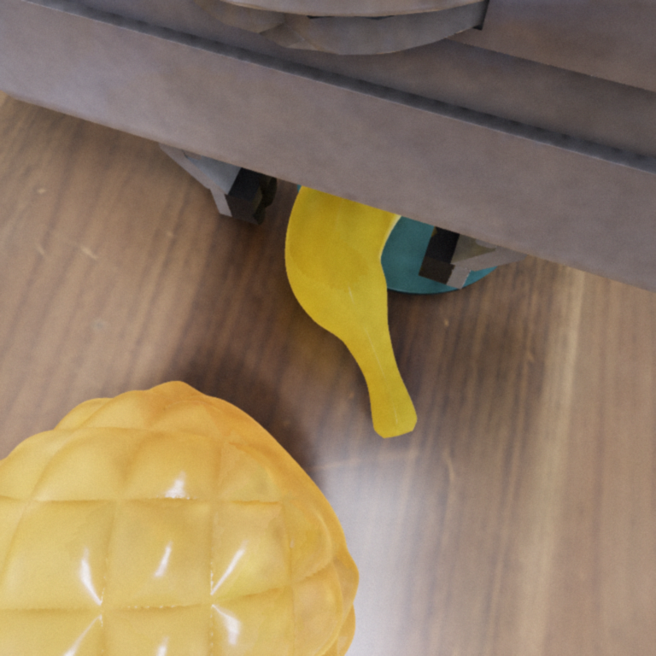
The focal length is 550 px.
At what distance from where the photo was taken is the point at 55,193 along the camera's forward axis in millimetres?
195

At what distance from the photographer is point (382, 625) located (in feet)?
0.527

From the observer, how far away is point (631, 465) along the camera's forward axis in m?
0.186

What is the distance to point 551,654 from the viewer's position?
163 mm

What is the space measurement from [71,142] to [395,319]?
5.37 inches

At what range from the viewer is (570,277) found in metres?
0.208

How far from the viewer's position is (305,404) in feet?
0.591

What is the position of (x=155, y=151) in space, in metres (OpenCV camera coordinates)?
(-0.065, -0.066, 0.206)

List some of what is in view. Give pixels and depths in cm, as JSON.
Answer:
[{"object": "yellow toy banana", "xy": [329, 263], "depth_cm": 15.7}]

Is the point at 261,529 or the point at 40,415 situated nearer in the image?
the point at 261,529

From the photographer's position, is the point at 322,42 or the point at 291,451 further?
the point at 291,451

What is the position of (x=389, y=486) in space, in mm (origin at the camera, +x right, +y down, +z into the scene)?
(19, 50, 174)

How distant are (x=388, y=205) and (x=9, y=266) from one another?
0.134 meters

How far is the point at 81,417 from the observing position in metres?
0.111

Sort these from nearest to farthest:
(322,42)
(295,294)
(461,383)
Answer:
1. (322,42)
2. (295,294)
3. (461,383)

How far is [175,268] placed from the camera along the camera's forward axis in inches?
7.51

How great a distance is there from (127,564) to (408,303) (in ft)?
0.444

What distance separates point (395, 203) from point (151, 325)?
0.097 m
